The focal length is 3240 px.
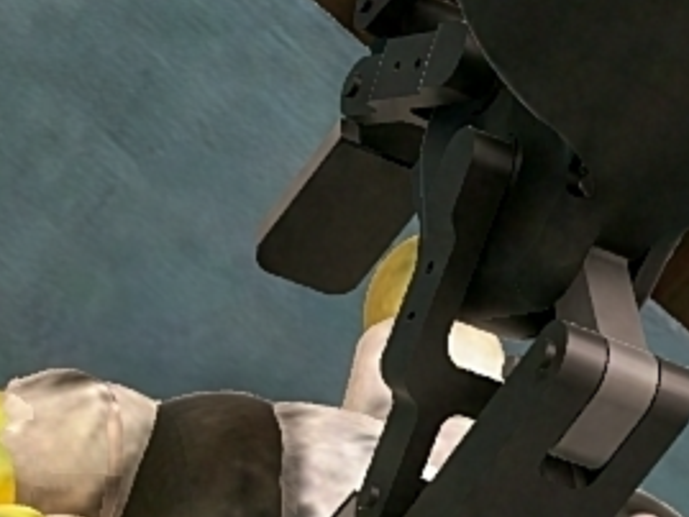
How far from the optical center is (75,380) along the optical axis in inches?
24.94

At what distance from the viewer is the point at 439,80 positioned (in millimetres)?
554

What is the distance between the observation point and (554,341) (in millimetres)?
497

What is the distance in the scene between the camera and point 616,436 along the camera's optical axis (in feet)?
1.646

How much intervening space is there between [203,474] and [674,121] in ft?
0.507

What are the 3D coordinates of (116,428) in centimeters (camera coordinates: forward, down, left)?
(62.8, 3.3, 4.4)

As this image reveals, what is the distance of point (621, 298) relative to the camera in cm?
51.3

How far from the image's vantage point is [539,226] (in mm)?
519

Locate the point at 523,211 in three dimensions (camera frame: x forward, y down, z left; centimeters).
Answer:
(52.6, -0.8, -2.9)

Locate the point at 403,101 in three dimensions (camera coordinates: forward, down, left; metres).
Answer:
(0.576, -0.028, -0.010)

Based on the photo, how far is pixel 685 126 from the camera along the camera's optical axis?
19.62 inches

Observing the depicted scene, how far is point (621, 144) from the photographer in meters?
0.503

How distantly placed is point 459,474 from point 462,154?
0.183 ft

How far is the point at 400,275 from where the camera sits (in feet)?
2.224

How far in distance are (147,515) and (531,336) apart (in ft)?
0.354
